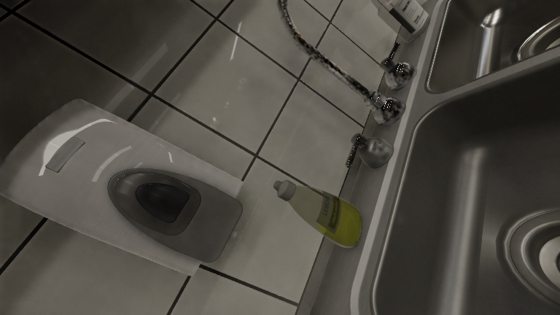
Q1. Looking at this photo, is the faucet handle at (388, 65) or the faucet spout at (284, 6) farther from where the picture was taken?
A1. the faucet handle

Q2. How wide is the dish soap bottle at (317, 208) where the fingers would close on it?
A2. around 7 cm

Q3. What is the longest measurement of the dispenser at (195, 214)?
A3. around 15 cm

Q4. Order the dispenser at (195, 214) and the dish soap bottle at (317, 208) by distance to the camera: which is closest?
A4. the dispenser

